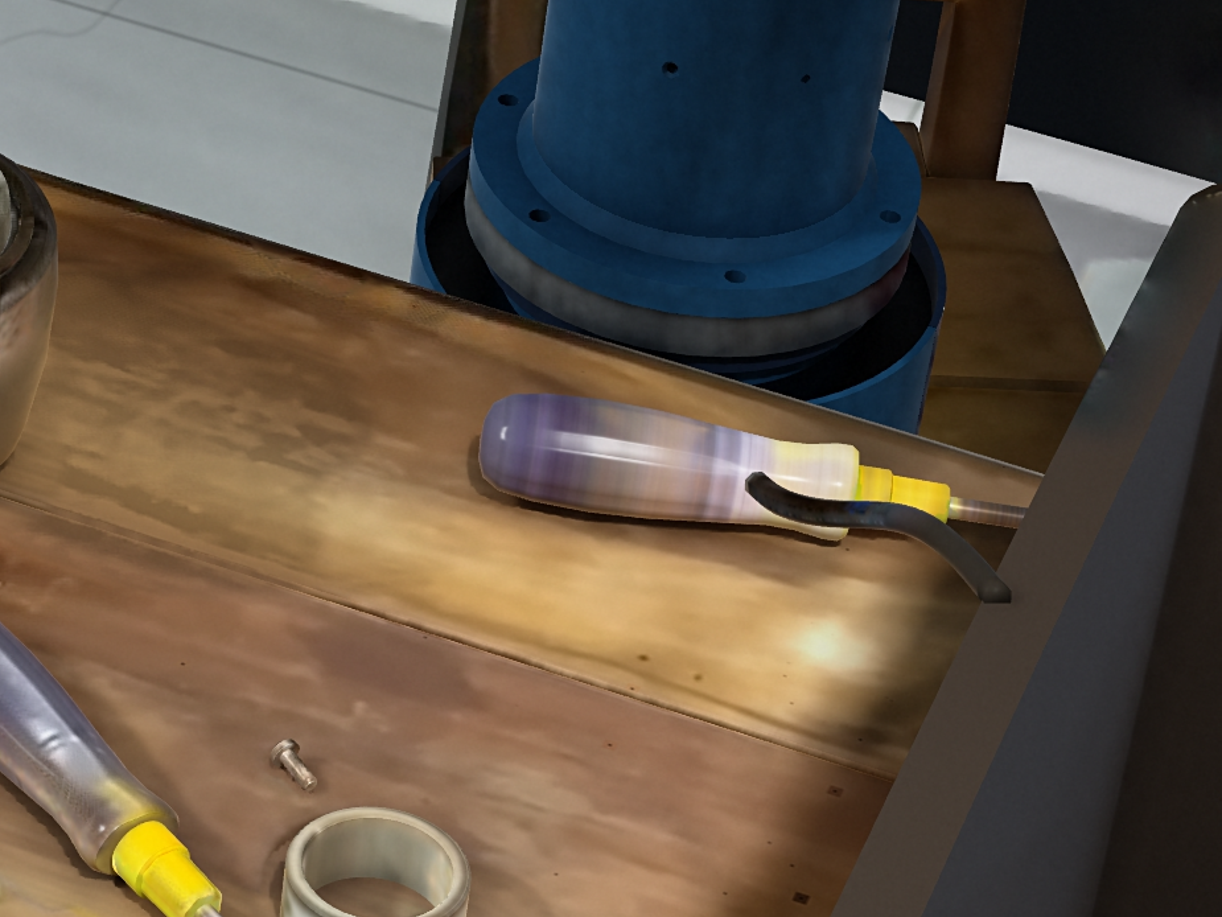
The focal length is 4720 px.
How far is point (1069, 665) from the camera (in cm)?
83.8
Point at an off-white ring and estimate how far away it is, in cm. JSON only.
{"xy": [439, 879], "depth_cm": 101.1}
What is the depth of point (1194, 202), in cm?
90.6
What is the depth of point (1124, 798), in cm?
98.2
